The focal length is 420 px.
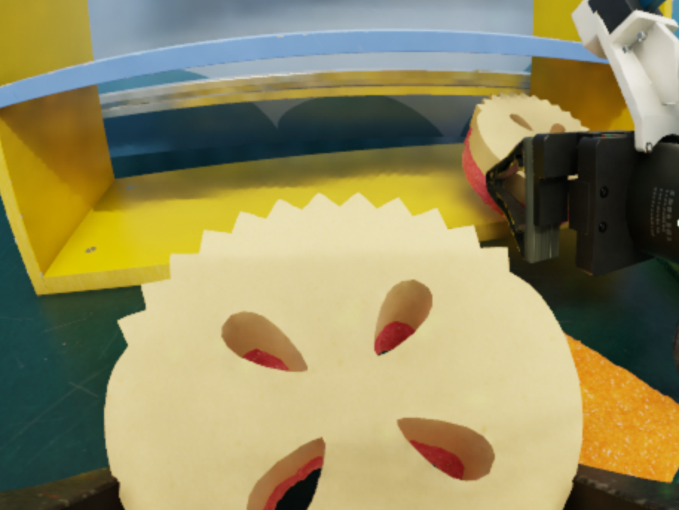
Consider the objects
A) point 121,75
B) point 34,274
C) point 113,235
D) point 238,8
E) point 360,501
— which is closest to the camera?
point 360,501

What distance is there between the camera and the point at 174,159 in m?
0.500

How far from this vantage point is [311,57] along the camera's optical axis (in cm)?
50.3

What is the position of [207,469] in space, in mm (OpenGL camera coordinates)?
(-23, -39, -67)

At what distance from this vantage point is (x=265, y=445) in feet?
0.230

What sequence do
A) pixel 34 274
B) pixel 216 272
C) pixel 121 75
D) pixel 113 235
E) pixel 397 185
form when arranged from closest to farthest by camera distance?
pixel 216 272 < pixel 121 75 < pixel 34 274 < pixel 113 235 < pixel 397 185

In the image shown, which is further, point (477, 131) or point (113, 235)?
point (113, 235)

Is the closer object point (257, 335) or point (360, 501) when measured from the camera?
point (360, 501)

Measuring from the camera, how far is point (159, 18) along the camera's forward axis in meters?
0.462

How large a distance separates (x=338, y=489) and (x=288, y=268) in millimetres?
48

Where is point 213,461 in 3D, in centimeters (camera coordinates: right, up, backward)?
(-2.2, -3.7, -6.8)

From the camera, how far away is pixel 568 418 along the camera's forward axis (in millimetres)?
72

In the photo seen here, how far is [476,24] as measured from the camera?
48.4cm

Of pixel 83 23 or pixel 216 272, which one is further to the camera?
pixel 83 23

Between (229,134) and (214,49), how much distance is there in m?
0.367

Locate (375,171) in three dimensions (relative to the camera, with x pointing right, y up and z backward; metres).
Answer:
(0.033, 0.077, -0.387)

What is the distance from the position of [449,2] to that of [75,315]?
0.537 m

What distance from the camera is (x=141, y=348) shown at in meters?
0.080

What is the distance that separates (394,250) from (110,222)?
0.295 metres

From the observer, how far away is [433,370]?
80mm

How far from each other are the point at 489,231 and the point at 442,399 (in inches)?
9.43

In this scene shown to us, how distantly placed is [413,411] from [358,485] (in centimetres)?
1.7

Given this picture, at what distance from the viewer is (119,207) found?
1.109 ft
